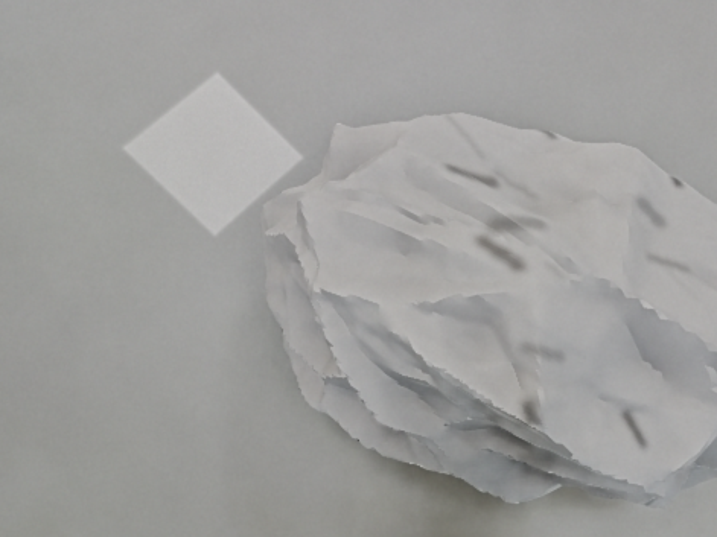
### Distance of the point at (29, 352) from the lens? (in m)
0.163 m.

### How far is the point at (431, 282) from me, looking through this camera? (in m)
0.103 m.

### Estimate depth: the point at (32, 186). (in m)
0.167 m.

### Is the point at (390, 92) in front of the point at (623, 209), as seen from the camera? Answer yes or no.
No.

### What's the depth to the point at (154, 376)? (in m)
0.163 m.

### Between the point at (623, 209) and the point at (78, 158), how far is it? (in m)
0.136 m.

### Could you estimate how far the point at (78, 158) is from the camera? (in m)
0.168 m.

